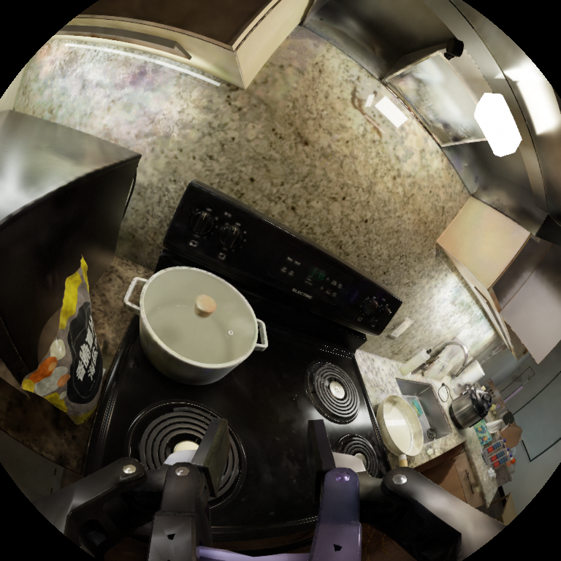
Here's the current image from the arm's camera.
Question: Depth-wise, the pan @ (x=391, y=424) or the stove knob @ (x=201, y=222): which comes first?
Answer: the stove knob

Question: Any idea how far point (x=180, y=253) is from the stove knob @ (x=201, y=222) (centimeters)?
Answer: 10.9 centimeters

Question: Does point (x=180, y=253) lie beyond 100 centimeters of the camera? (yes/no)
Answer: no

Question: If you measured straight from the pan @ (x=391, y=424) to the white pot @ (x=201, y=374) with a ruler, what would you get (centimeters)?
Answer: 79.2 centimeters

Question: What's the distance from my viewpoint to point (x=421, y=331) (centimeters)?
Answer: 101.5 centimeters

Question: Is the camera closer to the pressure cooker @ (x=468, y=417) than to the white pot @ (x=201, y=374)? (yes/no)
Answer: no

